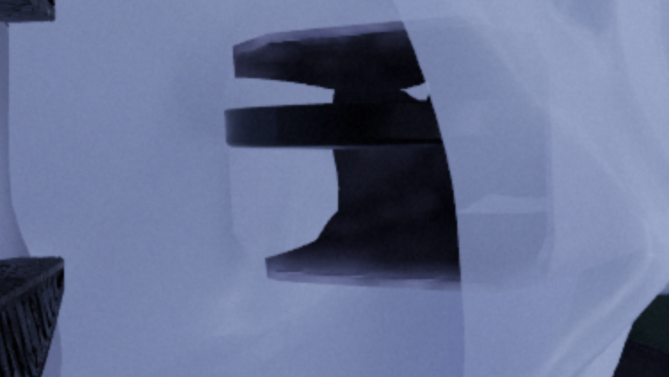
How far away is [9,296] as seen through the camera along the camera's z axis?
0.167 metres

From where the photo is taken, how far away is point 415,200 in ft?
1.296

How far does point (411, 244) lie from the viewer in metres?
0.337

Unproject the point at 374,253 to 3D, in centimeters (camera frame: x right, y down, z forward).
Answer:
(1.2, 1.9, 31.9)

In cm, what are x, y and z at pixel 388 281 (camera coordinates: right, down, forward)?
(1.4, 2.4, 28.6)

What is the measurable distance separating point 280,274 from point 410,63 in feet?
0.335

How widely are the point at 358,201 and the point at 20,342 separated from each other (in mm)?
202

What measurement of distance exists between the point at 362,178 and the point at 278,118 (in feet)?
0.352

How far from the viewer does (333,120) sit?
255 mm

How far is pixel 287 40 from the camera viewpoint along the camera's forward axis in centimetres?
29.9

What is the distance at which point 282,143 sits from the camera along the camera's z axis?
26.3 cm

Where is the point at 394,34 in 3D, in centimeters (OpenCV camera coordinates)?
(1.5, -3.9, 28.0)

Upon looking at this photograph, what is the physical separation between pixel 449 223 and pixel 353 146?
0.138 metres

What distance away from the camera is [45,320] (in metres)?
0.184

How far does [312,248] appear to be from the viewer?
32.7 cm

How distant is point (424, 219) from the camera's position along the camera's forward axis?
1.286 feet
